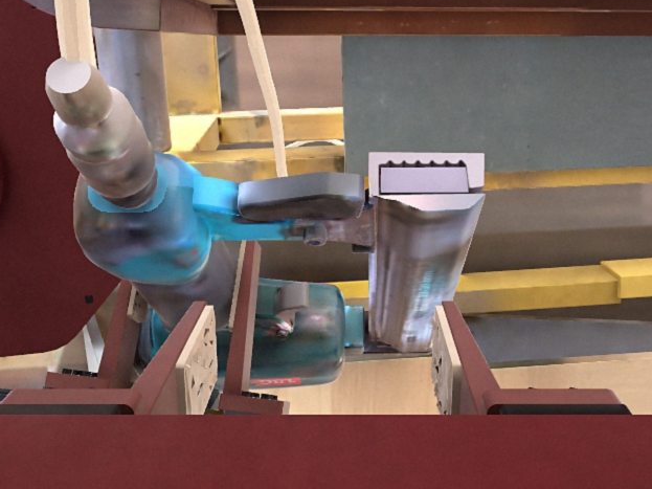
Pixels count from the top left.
Q1. How far does the surface at x=562, y=399 lie from the point of view of this shot?
A1. 5.6 inches

Q2. Estimate the distance from the camera to the cream air hose @ x=74, y=13.
A2. 7.2 inches

Q3. How much distance separates the camera from the surface at x=53, y=285?
A3. 44.0 inches

Q4. At what distance from the camera does the surface at x=555, y=311 appear?
A4. 55.7 inches

